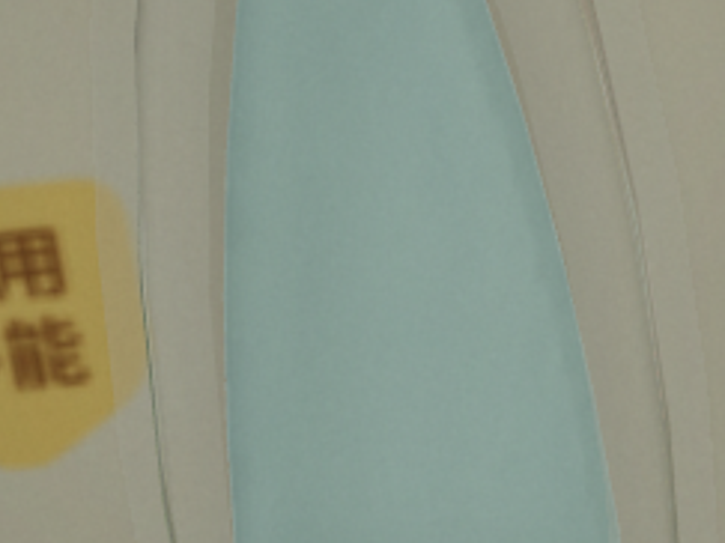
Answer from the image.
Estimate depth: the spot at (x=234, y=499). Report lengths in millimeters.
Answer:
137 millimeters.
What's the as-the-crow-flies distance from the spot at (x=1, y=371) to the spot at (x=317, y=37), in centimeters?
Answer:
3.6 centimeters.
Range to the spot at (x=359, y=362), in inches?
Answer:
5.2 inches.
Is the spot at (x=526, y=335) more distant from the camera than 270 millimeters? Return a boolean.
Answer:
False
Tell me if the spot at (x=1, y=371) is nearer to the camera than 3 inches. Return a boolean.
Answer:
False
